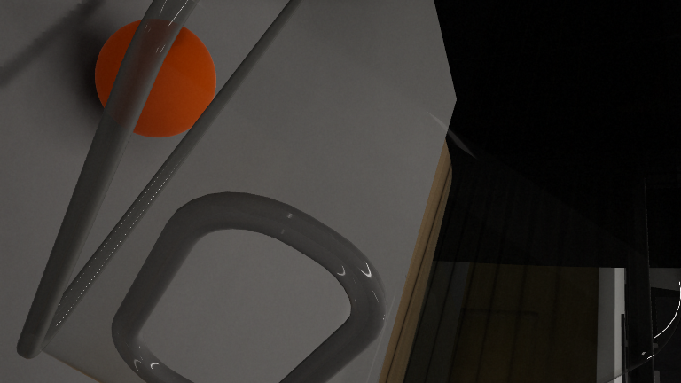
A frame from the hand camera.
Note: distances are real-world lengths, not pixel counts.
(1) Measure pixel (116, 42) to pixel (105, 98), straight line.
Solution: Approximately 19 mm
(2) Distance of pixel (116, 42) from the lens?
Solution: Approximately 230 mm
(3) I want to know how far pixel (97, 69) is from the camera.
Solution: Approximately 234 mm
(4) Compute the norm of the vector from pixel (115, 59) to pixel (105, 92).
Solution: Approximately 12 mm
